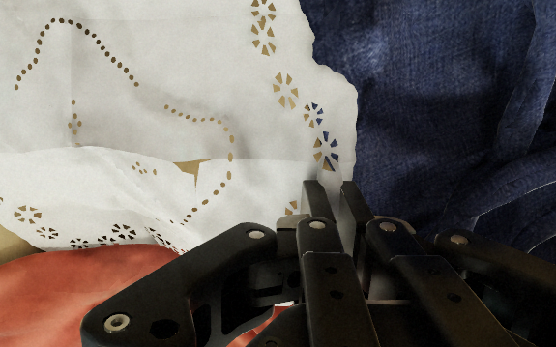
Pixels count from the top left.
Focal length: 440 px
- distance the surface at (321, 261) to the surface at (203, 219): 8.6 cm
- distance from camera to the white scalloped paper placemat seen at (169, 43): 17.9 cm
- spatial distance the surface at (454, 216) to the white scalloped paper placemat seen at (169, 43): 17.7 cm
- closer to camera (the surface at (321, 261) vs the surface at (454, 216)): the surface at (321, 261)
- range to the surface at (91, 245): 26.0 cm
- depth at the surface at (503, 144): 26.0 cm
